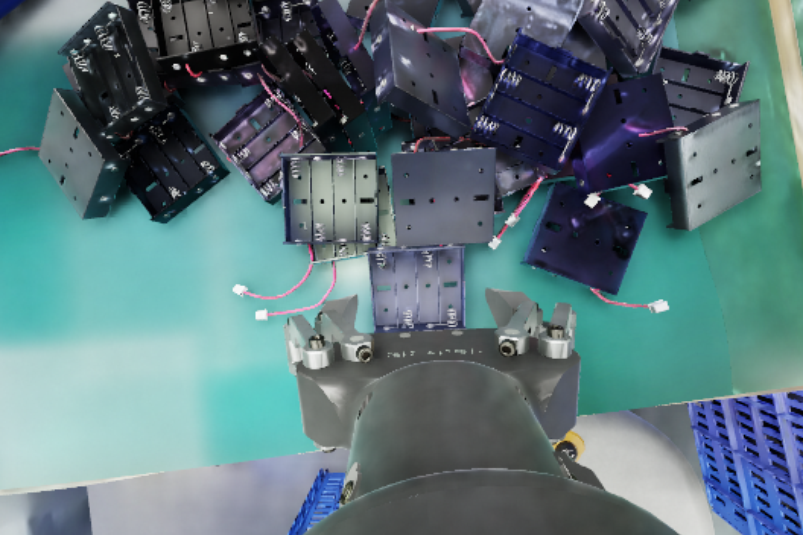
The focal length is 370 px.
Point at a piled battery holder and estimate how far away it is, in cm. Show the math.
Location: (186, 180)
Edges: (130, 192), (203, 135)
Apparent size = √((203 - 130)² + (192 - 135)²) = 93 px
Physical size ≈ 6.5 cm
Distance from the camera = focal length × physical size / apparent size = 370 × 6.5 / 93 = 25.9 cm
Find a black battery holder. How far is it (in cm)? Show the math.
Location: (418, 306)
Edges: (369, 290), (465, 287)
Apparent size = √((465 - 369)² + (290 - 287)²) = 96 px
Physical size ≈ 6.5 cm
Distance from the camera = focal length × physical size / apparent size = 370 × 6.5 / 96 = 25.1 cm
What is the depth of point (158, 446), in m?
0.28
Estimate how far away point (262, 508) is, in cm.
100.9
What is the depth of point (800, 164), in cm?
25.1
